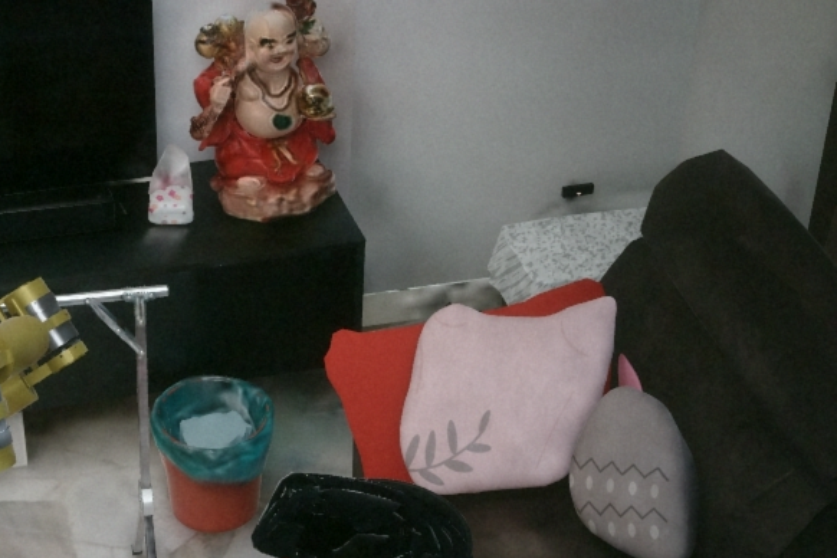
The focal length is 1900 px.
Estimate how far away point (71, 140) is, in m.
4.28
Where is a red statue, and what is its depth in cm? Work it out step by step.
Pixel: (269, 99)
Edges: (203, 111), (332, 111)
Size in the image = 332 − 203 = 129 px
True size ≈ 29.7 cm
Distance = focal length × true size ÷ size in the image = 1900 × 29.7 ÷ 129 = 437.4 cm
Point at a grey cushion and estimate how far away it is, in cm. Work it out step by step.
Pixel: (633, 452)
Edges: (610, 544), (672, 419)
Size in the image = √((672 − 610)² + (544 − 419)²) = 140 px
True size ≈ 26.3 cm
Distance = focal length × true size ÷ size in the image = 1900 × 26.3 ÷ 140 = 356.9 cm
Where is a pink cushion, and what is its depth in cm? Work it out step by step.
Pixel: (455, 439)
Edges: (404, 401), (603, 391)
Size in the image = √((603 − 404)² + (401 − 391)²) = 199 px
True size ≈ 38.9 cm
Distance = focal length × true size ÷ size in the image = 1900 × 38.9 ÷ 199 = 371.4 cm
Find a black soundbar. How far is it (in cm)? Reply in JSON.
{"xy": [2, 227], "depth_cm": 421.6}
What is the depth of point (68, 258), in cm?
421.8
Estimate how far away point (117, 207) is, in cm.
439.7
